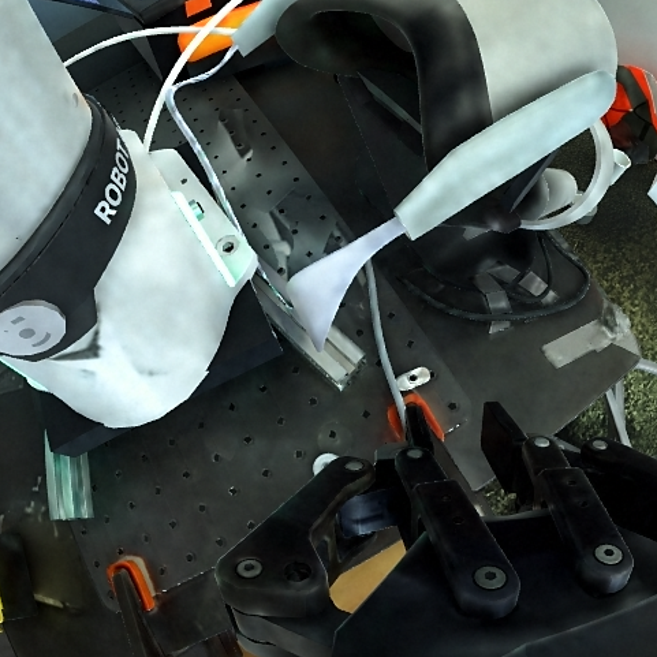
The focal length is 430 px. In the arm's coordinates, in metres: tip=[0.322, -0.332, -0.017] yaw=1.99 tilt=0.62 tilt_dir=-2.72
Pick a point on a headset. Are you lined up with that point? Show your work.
Headset: pixel (493, 17)
Going straight down, the gripper lands at: (427, 448)
Gap right in the image ≈ 0.021 m
Gap up in the image ≈ 0.142 m
Image right, in the arm's axes = (cos(yaw), sin(yaw)) = (cos(1.99), sin(1.99)) = (-0.407, 0.913)
Image up, in the arm's axes = (-sin(yaw), cos(yaw)) = (-0.913, -0.407)
Move = gap right × image right + gap up × image up = 0.021 × (-0.407, 0.913) + 0.142 × (-0.913, -0.407) = (-0.138, -0.039) m
Goal = tip + move = (0.322, -0.332) + (-0.138, -0.039) = (0.184, -0.371) m
Length of the move = √((-0.138)² + (-0.039)²) = 0.143 m
Lined up (within 0.02 m)? 0.143 ≥ 0.02, so no
